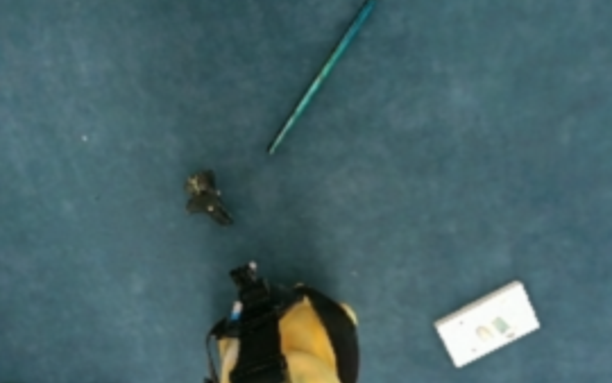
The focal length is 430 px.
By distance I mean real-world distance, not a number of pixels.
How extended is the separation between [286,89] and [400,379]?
0.339 metres

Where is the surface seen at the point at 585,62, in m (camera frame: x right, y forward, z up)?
(0.257, 0.415, 0.113)

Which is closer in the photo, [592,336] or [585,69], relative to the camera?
[585,69]

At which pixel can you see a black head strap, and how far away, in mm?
(257,307), 357 mm

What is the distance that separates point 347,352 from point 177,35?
306 millimetres

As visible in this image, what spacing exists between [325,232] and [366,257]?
5.1cm

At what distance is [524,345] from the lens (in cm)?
47.2

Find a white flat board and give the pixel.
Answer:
[472,320]

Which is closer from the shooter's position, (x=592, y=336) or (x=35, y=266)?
(x=35, y=266)

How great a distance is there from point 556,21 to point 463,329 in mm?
308

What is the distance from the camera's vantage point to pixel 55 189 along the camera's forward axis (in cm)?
39.7

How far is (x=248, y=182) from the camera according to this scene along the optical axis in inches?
16.16

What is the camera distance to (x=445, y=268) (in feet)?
1.460

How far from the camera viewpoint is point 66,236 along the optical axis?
0.406 meters

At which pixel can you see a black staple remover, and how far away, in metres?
(214, 209), 0.390 metres

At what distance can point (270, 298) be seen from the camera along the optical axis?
372mm

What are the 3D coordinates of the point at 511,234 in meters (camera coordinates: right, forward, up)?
(0.212, 0.443, -0.049)

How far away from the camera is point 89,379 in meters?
0.437

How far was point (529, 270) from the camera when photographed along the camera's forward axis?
1.488 feet
